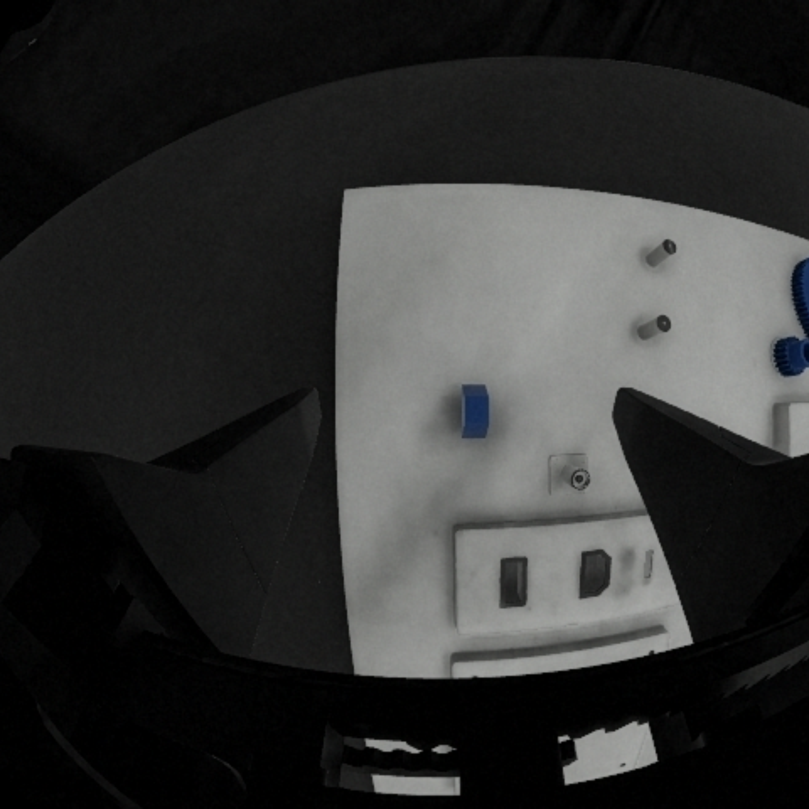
**Question:** Euclidean distance, fingertips → the blue trapezoidal peg at (471,407)?
**Answer:** Measured at the fingertips, my distance to the blue trapezoidal peg at (471,407) is 3.1 cm.

**Question:** What three-part shift, in the hand's frame, reaches the small blue gear at (791,353)?
**Answer:** Measured from the fingertips in the gripper frame, the small blue gear at (791,353) lies 18.3 cm right, 0.2 cm up and 5.3 cm forward.

**Question:** Work out how far the gripper fingertips are from the spot at pixel (659,83).
**Answer:** The distance from the fingertips to the spot at pixel (659,83) is 28.3 cm.

**Question:** wrist camera vertical offset from the tool axis to the spot at pixel (727,241)
**Answer:** In the end effector frame, the vertical misalignment between the approach axis and the spot at pixel (727,241) is 5.1 cm up.

**Question:** Would you say the spot at pixel (727,241) is left or right of the gripper?
**Answer:** To bring the tool in line with the spot at pixel (727,241), nudge it right.

**Question:** To grab the spot at pixel (385,363), do I steer left or right?
**Answer:** To center on the spot at pixel (385,363), the arm must translate left.

**Question:** Camera-to-spot at pixel (727,241) range?
**Answer:** The spot at pixel (727,241) is at a depth of 17.3 cm.

